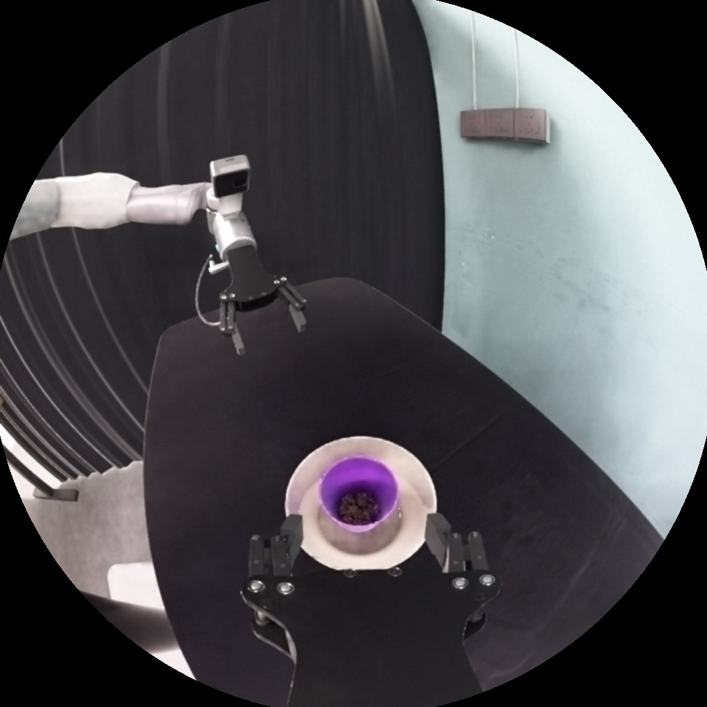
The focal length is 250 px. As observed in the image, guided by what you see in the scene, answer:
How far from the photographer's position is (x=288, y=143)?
527 mm

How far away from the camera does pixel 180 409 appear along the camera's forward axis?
0.347 m

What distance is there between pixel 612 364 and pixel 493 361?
1.302 ft

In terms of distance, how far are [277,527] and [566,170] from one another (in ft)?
2.712

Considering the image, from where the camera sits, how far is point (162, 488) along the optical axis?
0.774 feet

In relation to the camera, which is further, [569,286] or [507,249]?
[507,249]

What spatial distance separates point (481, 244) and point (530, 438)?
0.547 metres

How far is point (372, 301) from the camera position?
2.010 ft

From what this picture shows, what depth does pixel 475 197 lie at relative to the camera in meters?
0.545

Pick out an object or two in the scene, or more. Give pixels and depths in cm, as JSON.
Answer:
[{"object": "purple cup", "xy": [335, 487], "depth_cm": 21.1}, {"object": "sockets", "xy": [512, 128], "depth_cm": 32.9}]

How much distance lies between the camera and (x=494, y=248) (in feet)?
1.893

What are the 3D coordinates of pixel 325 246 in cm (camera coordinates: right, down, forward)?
(-9.4, -35.7, 78.2)

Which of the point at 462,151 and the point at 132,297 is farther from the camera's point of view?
the point at 132,297

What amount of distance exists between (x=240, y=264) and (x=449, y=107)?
29.07 inches

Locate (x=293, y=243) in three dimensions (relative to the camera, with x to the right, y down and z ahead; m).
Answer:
(-0.191, -0.352, 0.731)

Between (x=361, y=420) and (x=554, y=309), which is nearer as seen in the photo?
(x=361, y=420)

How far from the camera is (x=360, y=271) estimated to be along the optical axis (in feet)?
2.755

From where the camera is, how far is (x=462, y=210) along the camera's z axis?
58.5 centimetres
